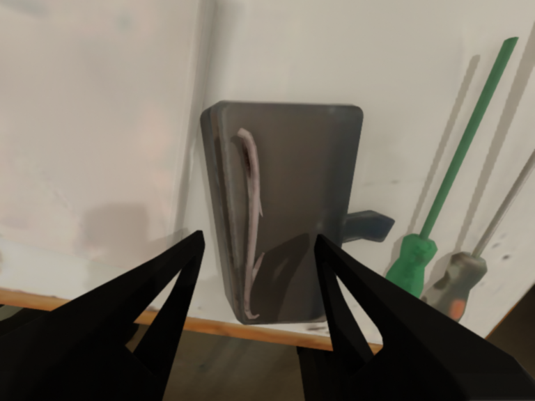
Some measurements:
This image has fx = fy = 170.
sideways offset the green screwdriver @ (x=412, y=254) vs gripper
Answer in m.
right by 0.119 m
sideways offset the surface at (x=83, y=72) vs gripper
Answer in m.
left by 0.098 m
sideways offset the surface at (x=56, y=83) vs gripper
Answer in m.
left by 0.116 m
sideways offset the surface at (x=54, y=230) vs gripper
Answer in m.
left by 0.157 m
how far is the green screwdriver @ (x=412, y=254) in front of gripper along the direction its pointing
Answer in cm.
1.1 cm
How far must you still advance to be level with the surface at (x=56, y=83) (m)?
0.040 m
